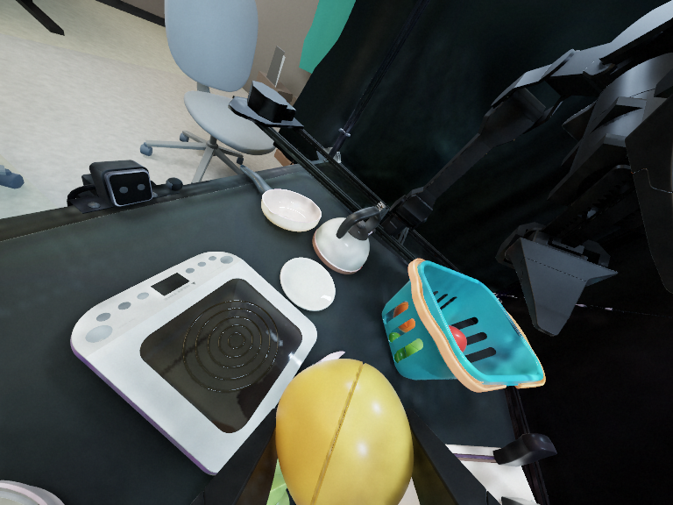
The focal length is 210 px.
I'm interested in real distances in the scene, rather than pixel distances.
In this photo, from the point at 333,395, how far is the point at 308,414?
0.010 m

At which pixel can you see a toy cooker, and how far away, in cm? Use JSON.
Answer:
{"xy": [187, 361], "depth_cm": 18.5}

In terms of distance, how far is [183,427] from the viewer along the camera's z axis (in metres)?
0.161

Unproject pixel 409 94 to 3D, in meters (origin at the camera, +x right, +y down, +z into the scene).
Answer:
(0.202, -0.436, 0.583)

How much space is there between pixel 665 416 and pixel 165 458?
635mm

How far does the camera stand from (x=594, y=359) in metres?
0.414

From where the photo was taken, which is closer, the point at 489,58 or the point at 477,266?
the point at 489,58

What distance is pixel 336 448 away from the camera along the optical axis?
0.208 feet

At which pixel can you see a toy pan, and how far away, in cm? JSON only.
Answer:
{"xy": [305, 209], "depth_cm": 45.5}

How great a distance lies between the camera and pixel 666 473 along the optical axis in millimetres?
276

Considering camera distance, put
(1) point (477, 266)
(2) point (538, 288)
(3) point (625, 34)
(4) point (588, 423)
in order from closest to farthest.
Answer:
(2) point (538, 288) → (3) point (625, 34) → (4) point (588, 423) → (1) point (477, 266)

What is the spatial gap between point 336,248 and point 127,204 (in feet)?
0.960

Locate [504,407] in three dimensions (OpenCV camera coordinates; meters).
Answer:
(0.351, 0.323, 0.441)

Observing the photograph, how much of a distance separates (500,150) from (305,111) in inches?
25.72

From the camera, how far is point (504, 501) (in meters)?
0.167

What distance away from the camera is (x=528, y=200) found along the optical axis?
1.904ft

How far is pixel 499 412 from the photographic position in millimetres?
422

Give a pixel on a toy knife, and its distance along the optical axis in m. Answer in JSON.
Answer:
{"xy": [519, 453], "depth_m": 0.165}

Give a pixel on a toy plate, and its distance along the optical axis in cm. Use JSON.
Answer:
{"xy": [316, 293], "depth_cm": 35.1}

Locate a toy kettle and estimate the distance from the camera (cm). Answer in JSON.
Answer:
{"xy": [336, 256], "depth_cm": 39.0}

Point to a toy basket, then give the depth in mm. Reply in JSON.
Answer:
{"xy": [421, 273], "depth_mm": 313}

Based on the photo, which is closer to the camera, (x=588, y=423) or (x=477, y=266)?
(x=588, y=423)

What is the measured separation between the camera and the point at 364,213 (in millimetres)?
368
